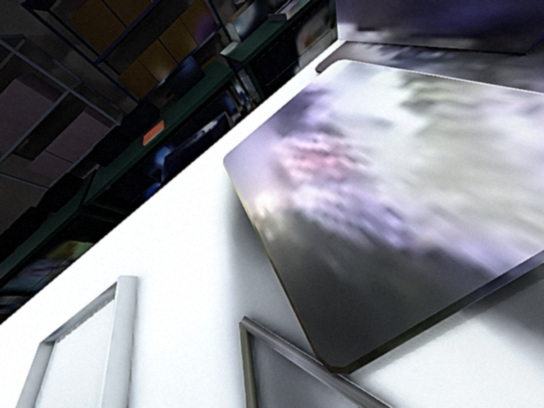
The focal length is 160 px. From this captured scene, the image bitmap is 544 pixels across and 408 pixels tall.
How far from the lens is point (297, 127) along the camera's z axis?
0.114 metres

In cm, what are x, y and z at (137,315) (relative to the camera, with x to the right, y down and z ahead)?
(-9.7, 8.1, 11.5)

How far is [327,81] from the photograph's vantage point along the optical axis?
121 millimetres

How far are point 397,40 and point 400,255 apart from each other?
154 millimetres

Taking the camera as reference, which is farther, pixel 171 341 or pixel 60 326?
pixel 60 326

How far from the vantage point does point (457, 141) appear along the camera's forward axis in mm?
66

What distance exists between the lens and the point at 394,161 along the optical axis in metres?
0.074

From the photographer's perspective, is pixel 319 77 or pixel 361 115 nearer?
pixel 361 115

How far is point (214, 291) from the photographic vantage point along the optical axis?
96mm

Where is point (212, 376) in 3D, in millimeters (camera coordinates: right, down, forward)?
(-29, 83, 76)

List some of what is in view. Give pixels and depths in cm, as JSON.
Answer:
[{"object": "shallow tray", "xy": [76, 367], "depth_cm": 11.4}]

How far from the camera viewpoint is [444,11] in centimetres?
8.7

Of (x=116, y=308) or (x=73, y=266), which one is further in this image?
(x=73, y=266)

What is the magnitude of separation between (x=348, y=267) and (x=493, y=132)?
3.03 inches

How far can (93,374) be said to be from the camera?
0.342 ft

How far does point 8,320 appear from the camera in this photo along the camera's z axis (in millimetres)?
211

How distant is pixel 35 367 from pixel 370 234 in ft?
0.859

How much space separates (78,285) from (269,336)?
0.772 feet
